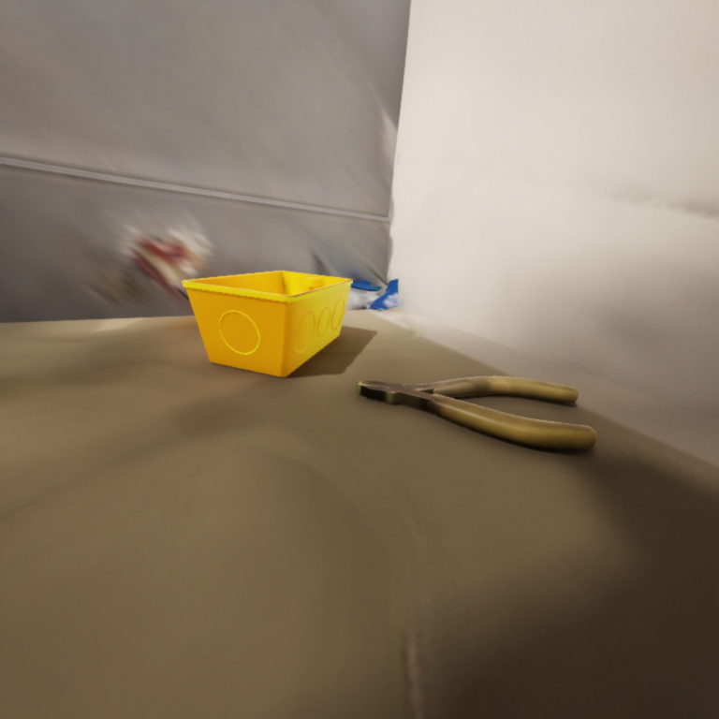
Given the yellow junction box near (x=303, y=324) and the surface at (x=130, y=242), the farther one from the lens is the surface at (x=130, y=242).
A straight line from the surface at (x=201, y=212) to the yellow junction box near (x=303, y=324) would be 0.219 meters long.
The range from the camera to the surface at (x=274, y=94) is 0.288 meters.
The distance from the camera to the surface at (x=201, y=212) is 0.287 meters.
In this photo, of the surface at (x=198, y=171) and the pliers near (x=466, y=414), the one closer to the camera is the pliers near (x=466, y=414).
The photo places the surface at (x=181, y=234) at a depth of 0.282 meters.
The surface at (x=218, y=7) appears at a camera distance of 0.247 meters.
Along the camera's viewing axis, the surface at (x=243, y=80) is 0.273 meters out.
